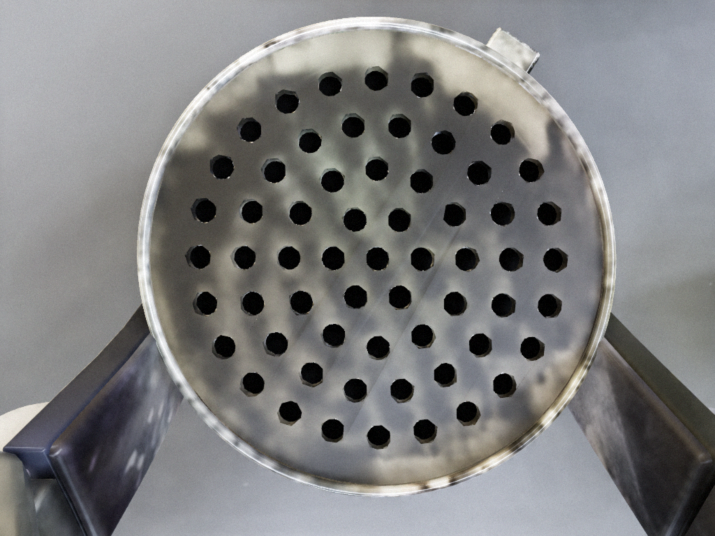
[request] The round drip tray @ column 296, row 288 — depth, in cm? Roughly is fine.
[reply] 8
[request] Length of the straight line joining the round drip tray @ column 296, row 288 and the spot at column 83, row 135, in cm? Roughly is fine.
[reply] 13
[request] What is the distance between the camera and the spot at column 526, row 335, in cm? Roughly is fine.
[reply] 8
[request] How far is the spot at column 607, row 477 from the spot at column 255, row 26, in cm? Roughly is fine.
[reply] 21
[request] How far is the spot at column 532, row 400 to the spot at column 452, row 227, in cm? Roughly is fine.
[reply] 4
[request] Nearer to camera: the spot at column 532, row 400, or the spot at column 83, row 135?
[reply] spot at column 532, row 400
[request] What's the range from the camera to the spot at column 452, row 227, in cm? Roughly is fine.
[reply] 8
